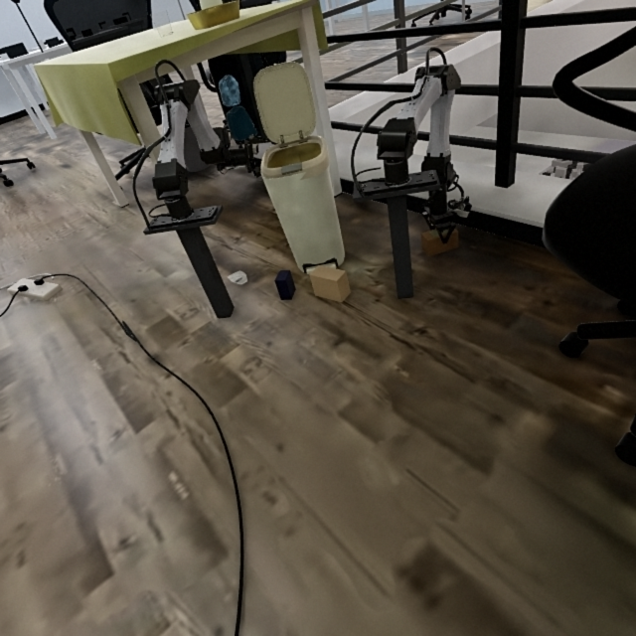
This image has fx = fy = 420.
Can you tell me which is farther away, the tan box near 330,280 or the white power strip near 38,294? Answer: The white power strip.
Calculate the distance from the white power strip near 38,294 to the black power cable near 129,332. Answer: 2.1 ft.
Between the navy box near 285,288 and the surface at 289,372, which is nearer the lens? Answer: The surface at 289,372.
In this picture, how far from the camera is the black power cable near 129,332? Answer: 5.0 ft.
